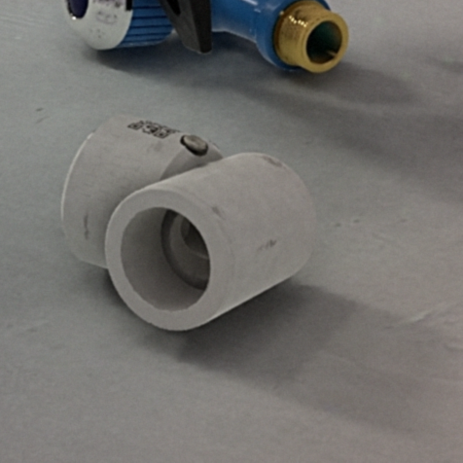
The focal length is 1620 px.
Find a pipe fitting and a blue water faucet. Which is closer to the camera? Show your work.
Pipe fitting: pixel (210, 246), depth ≈ 36.4 cm
Blue water faucet: pixel (304, 33), depth ≈ 53.4 cm
Compare the depths: 36.4 < 53.4
Closer to the camera: pipe fitting
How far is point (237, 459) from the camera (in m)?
0.337
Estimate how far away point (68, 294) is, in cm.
40.9
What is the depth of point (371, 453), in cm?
33.8
